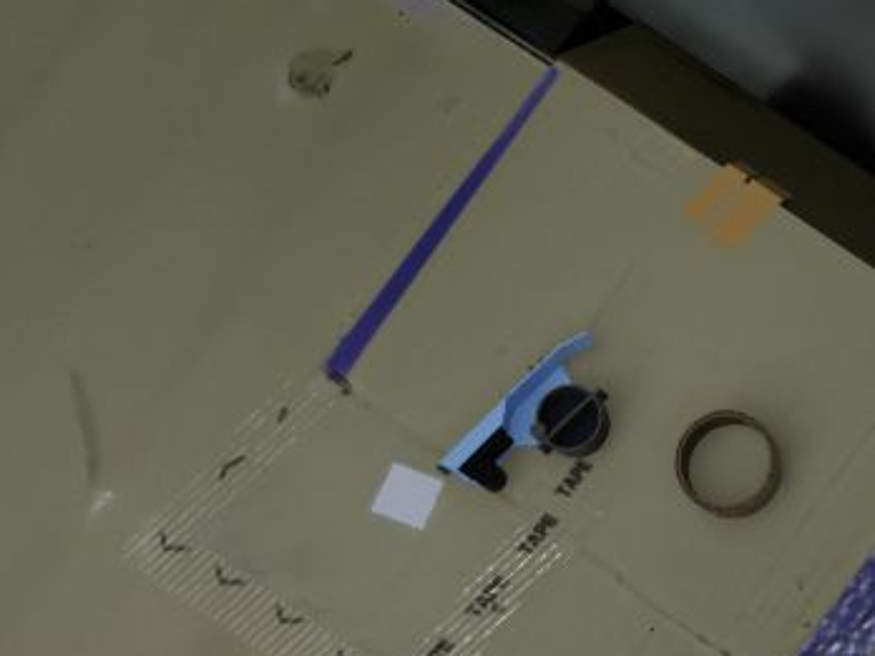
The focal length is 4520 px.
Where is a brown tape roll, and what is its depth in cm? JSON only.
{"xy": [722, 415], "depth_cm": 436.8}
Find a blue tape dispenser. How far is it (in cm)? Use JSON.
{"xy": [579, 418], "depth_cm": 440.8}
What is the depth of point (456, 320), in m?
4.47
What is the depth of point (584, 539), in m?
4.41
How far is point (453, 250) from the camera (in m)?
4.49
